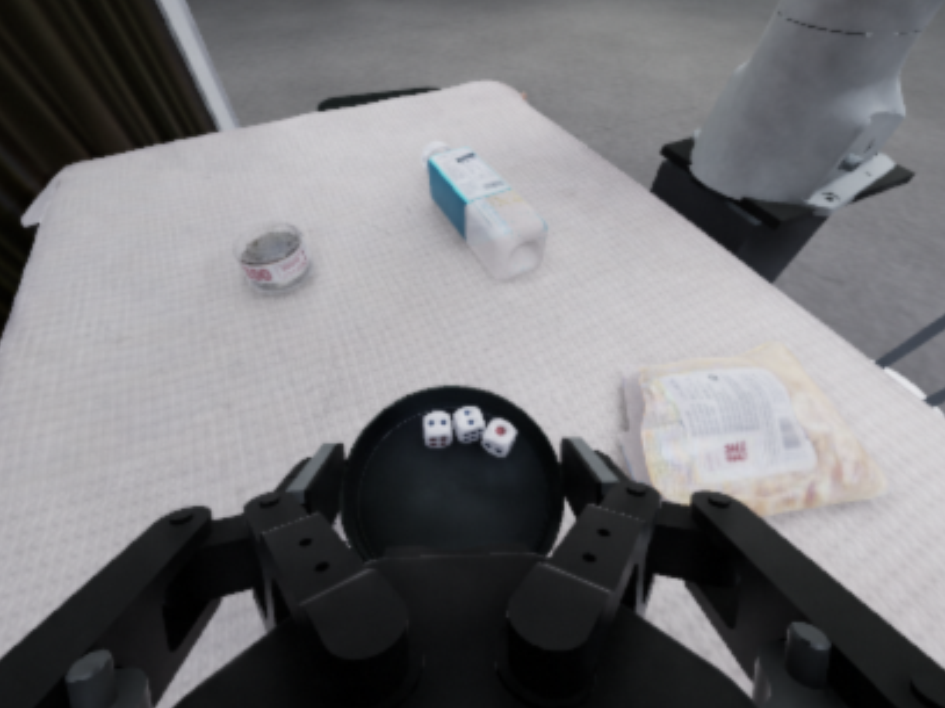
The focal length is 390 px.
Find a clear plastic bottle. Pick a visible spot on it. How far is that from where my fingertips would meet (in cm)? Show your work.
Where the fingertips would meet: pixel (453, 460), depth ≈ 15.2 cm
Clear plastic bottle: pixel (484, 196), depth ≈ 34.7 cm
Forward = object depth − fingertip depth = 34.7 − 15.2 = 19.5 cm
Right of the fingertips ≈ 2.3 cm
Down from the fingertips ≈ -18.0 cm
Total distance = √(forward² + right² + down²) = √(19.5² + 2.3² + (-18.0)²) = 26.6 cm
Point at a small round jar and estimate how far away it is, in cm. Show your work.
Position in the image: (279, 249)
Edge pixels: (241, 268), (303, 236)
Apparent span = √((303 − 241)² + (268 − 236)²) = 70 px
Physical span ≈ 5.7 cm
Depth = focal length × physical span / apparent span = 390 × 5.7 / 70 = 31.8 cm
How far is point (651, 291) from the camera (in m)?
0.344
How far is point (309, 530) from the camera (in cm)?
8.1
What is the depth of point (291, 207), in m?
0.431
